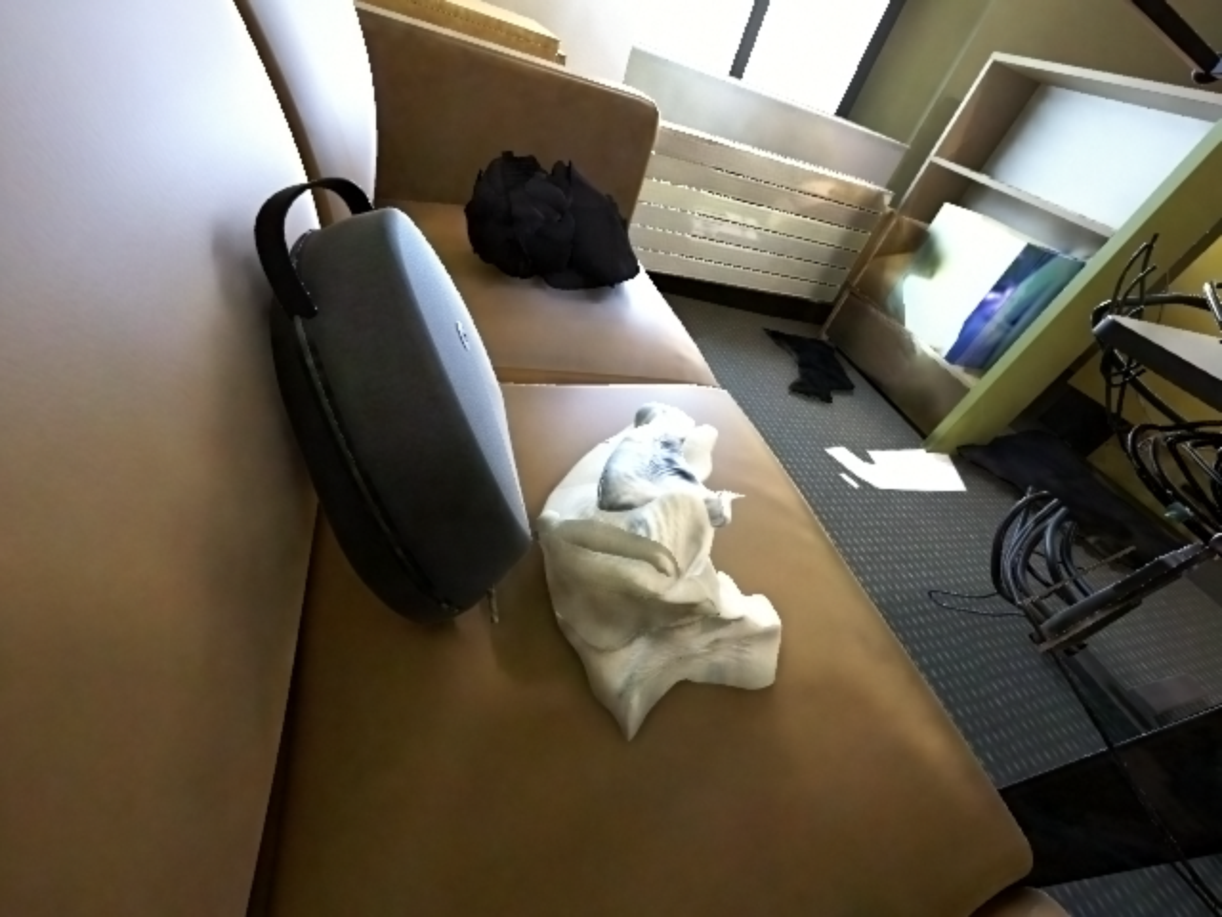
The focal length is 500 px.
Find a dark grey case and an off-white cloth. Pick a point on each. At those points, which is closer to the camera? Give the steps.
Dark grey case: pixel (415, 362), depth ≈ 26.0 cm
Off-white cloth: pixel (697, 619), depth ≈ 33.1 cm
Depths: 26.0 < 33.1
Closer: dark grey case
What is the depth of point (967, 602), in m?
1.239
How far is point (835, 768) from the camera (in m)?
0.354
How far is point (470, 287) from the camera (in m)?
0.730
